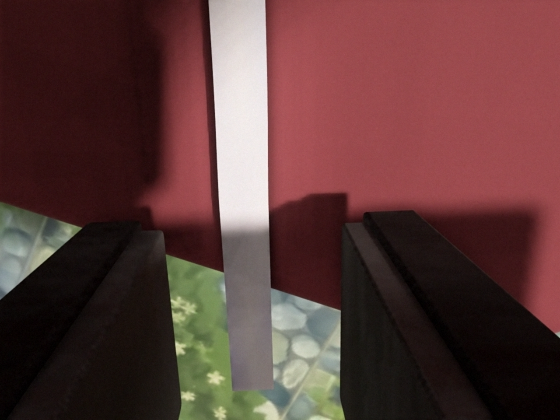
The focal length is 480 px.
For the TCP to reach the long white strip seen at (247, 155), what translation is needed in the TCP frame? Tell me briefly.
Should be 1 millimeter left, 20 millimeters up and 13 millimeters forward.
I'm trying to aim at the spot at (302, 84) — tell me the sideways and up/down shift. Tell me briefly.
Slide 7 millimeters right and 29 millimeters up.
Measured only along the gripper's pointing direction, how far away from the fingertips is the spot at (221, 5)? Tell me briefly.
Something like 13 millimeters.
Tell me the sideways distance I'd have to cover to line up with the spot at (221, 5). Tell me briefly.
From here, 4 millimeters left.
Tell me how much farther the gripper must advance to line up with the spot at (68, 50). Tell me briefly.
It's 20 millimeters.
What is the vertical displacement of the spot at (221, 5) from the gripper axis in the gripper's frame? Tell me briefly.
40 millimeters up in the tool frame.
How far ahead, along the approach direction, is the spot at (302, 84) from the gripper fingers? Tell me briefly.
Estimated 20 millimeters.
